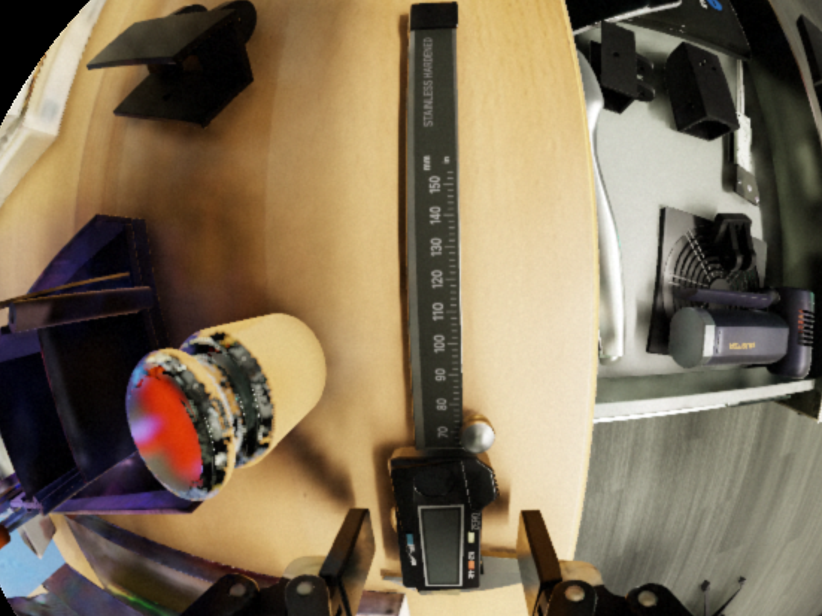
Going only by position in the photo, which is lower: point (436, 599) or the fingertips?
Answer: point (436, 599)
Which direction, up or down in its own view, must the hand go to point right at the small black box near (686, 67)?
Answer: up
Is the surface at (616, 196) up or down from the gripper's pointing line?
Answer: up
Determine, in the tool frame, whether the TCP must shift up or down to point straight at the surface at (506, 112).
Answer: up
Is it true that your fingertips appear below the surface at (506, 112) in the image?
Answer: yes
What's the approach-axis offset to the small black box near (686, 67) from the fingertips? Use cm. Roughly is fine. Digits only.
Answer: 12
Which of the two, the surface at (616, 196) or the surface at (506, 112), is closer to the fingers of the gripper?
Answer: surface at (506, 112)
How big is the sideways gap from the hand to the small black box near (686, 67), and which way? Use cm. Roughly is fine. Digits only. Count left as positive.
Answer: -20
